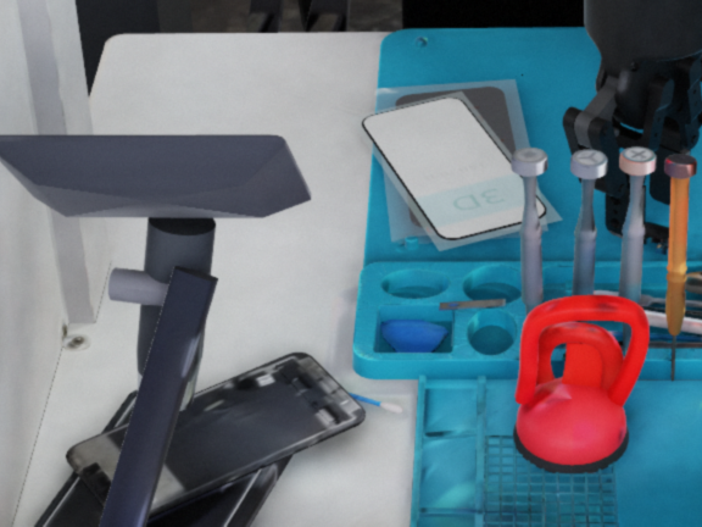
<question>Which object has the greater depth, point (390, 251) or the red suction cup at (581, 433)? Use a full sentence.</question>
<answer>In terms of distance to the camera, between point (390, 251) and the red suction cup at (581, 433) the larger belongs to point (390, 251).</answer>
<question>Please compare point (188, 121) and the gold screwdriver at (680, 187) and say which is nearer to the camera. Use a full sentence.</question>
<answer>The nearer to the camera, of point (188, 121) and the gold screwdriver at (680, 187), is the gold screwdriver at (680, 187).</answer>
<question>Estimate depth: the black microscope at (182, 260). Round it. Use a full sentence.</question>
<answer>From the lens, the black microscope at (182, 260) is about 0.98 metres away.</answer>
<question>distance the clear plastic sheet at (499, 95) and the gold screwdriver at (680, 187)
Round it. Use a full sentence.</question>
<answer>A string stretched from the clear plastic sheet at (499, 95) to the gold screwdriver at (680, 187) would measure 0.29 metres.</answer>
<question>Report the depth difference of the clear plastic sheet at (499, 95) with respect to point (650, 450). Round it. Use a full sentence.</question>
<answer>The additional distance from the camera to the clear plastic sheet at (499, 95), beyond point (650, 450), is 0.26 metres.</answer>
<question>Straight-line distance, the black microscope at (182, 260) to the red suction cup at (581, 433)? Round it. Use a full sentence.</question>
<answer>The estimated distance from the red suction cup at (581, 433) to the black microscope at (182, 260) is 0.22 metres.</answer>
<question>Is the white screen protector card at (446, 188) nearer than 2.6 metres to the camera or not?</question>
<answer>yes</answer>
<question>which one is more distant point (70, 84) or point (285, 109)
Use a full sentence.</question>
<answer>Of point (70, 84) and point (285, 109), the one sitting further away is point (285, 109).</answer>
